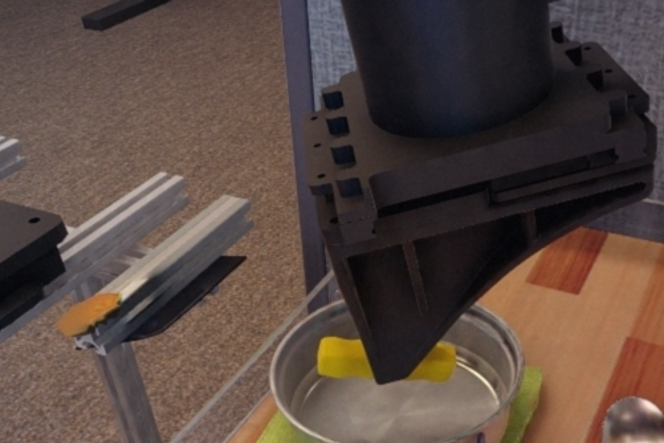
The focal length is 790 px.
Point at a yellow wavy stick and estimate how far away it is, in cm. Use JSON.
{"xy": [346, 362], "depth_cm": 29.0}
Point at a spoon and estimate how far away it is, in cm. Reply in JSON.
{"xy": [630, 438], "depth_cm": 32.0}
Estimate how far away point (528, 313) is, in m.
0.392
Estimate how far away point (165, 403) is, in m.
1.103
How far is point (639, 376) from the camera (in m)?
0.354
